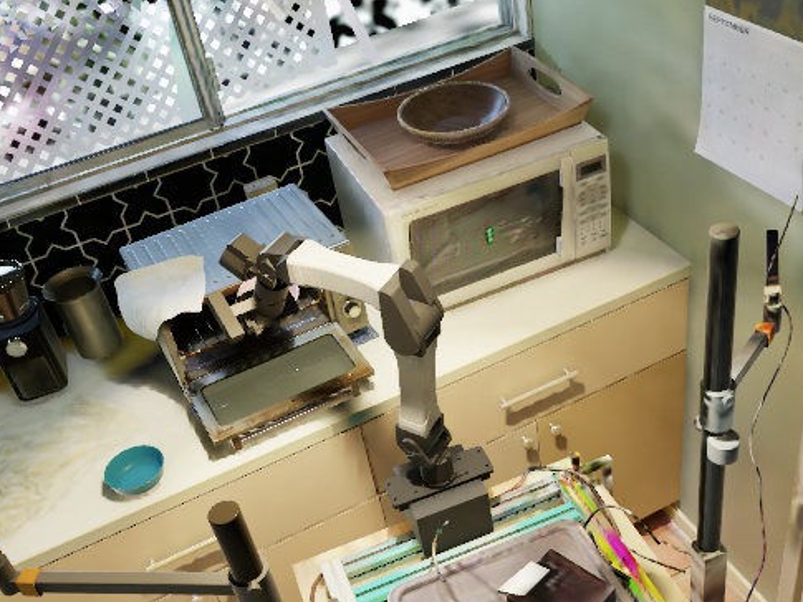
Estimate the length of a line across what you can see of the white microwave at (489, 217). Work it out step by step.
Actual size ≈ 61.7 cm
Opposite edges: (344, 225), (610, 211)
Size in the image = √((610 - 344)² + (225 - 211)²) = 266 px
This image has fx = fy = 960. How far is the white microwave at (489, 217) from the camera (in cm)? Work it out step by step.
Distance from the camera = focal length × actual size / size in the image = 960 × 61.7 / 266 = 222.7 cm
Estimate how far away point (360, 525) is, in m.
2.15
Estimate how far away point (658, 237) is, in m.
2.28
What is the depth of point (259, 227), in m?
2.06
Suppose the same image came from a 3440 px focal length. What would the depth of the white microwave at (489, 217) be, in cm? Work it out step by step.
Distance from the camera = focal length × actual size / size in the image = 3440 × 61.7 / 266 = 797.9 cm
